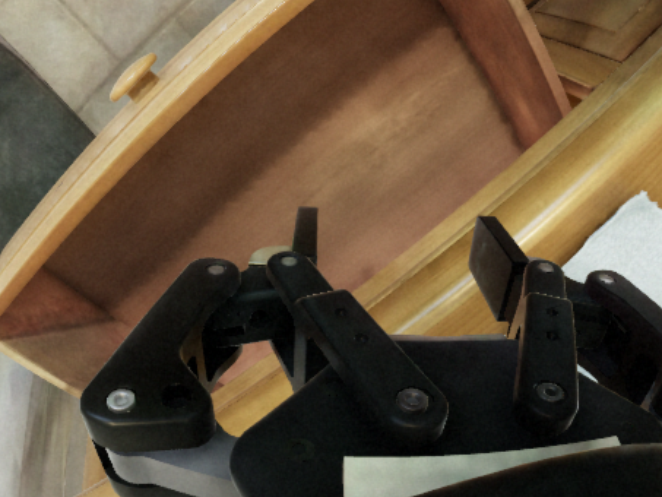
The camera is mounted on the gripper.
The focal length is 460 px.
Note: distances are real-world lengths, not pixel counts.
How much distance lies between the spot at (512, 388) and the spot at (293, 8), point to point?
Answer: 22.0 cm.
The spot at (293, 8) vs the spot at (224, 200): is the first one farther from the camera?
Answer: Nope.
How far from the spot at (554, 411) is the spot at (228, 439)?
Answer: 5.7 cm.
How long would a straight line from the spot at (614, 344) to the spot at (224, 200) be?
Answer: 37.1 cm.
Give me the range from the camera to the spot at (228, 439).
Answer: 7.7 cm.
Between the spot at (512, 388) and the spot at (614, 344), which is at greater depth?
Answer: The spot at (614, 344).
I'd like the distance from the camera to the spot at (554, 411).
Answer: 6.9 cm.
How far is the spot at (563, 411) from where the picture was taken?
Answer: 6.9 cm.
